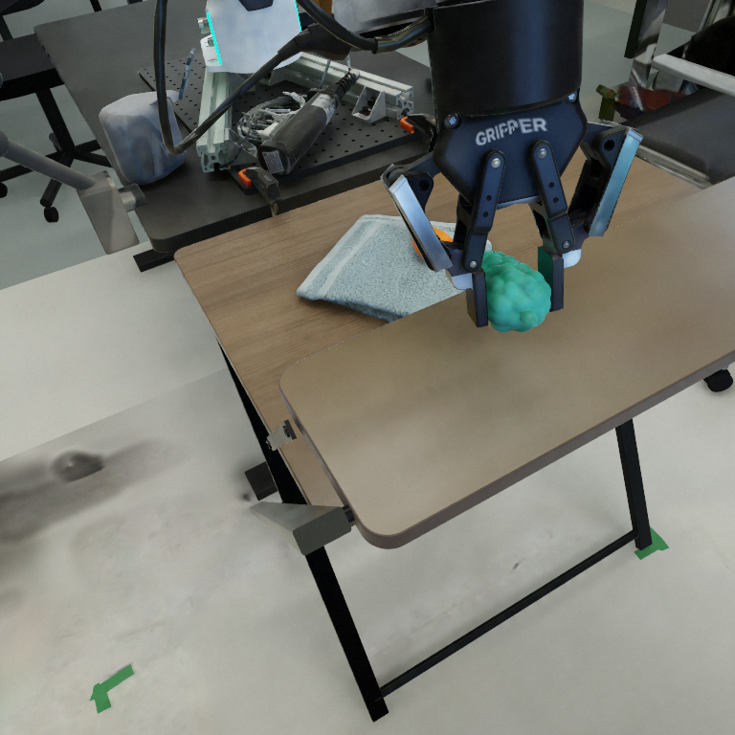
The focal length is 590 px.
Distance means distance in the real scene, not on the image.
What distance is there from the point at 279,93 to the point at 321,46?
76.8 centimetres

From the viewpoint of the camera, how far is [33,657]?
1100 mm

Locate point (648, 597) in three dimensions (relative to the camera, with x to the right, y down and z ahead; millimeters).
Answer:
(521, 427, 1098)

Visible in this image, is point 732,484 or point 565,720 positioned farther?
point 732,484

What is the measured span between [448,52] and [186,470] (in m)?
1.25

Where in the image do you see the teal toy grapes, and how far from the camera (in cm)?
[524,294], 34.6 cm

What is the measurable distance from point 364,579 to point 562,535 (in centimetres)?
40.9

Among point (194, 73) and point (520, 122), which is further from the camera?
point (194, 73)

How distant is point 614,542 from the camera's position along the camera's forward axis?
1124 millimetres

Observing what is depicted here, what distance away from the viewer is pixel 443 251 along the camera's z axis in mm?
331

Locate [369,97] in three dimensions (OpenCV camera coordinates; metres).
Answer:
(0.004, -0.427, 0.935)

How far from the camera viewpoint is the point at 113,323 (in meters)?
1.76

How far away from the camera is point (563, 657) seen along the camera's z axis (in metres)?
1.04

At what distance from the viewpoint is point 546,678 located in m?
1.02

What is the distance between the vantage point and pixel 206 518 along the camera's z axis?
128.1 centimetres

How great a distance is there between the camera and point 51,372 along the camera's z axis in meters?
1.64

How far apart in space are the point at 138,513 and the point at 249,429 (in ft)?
1.02
